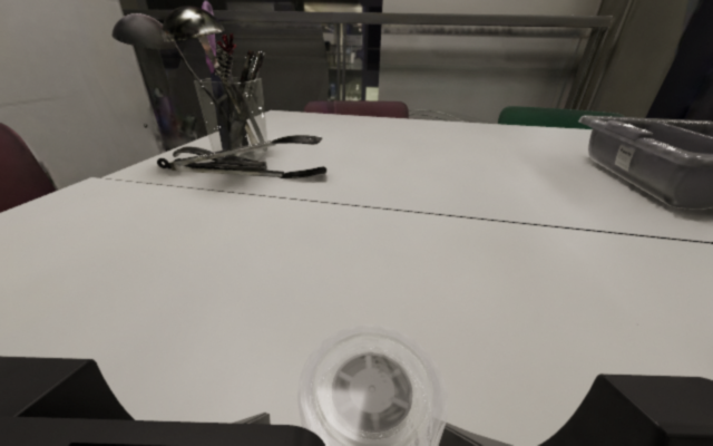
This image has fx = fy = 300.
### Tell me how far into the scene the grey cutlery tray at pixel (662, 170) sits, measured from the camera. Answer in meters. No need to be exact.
0.49 m

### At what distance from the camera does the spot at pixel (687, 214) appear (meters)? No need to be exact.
0.49 m

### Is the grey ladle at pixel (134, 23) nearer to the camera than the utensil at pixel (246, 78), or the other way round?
the grey ladle

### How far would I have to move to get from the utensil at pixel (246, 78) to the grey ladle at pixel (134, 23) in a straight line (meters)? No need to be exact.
0.20 m

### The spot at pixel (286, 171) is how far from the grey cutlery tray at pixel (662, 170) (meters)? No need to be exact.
0.67 m

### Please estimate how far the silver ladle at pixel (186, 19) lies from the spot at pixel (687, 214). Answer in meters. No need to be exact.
0.83 m

